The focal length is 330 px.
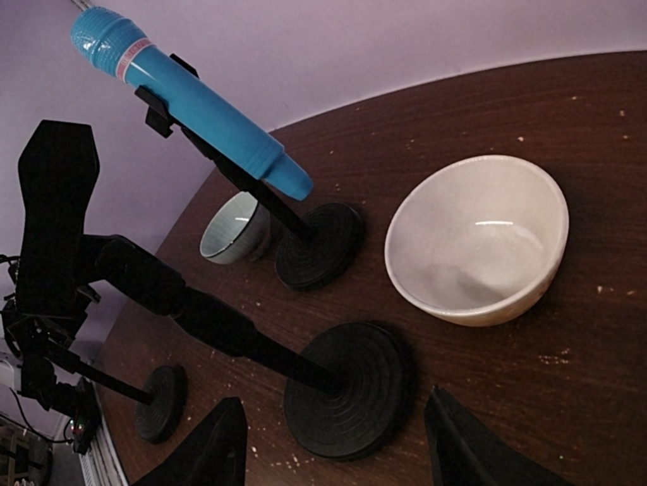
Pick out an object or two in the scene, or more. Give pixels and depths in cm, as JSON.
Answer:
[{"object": "blue microphone", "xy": [266, 160], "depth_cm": 22.4}, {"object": "light green bowl", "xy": [227, 235], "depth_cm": 46.1}, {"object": "black microphone stand", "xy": [311, 260], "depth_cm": 33.3}]

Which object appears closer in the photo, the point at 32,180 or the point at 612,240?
the point at 32,180

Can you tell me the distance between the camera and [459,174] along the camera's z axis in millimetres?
219

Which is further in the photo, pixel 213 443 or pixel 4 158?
pixel 4 158

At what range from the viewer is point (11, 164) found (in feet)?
1.768

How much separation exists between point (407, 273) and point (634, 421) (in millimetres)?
175

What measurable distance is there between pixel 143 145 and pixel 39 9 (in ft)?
1.797

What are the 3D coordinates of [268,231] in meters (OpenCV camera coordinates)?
(-0.070, -0.015, 0.415)

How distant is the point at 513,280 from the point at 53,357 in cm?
44.8

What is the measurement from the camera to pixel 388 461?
0.185 m

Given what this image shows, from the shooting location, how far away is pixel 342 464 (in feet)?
0.661

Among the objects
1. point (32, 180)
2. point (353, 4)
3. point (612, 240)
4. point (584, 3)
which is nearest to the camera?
point (32, 180)

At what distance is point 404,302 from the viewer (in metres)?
0.257

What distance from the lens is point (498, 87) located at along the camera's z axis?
13.29 inches

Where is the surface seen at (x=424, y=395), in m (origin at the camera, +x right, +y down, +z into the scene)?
(0.068, 0.103, 0.200)

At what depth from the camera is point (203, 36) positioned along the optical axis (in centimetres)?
60.0

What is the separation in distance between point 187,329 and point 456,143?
31.4 centimetres

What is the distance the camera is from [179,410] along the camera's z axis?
338mm
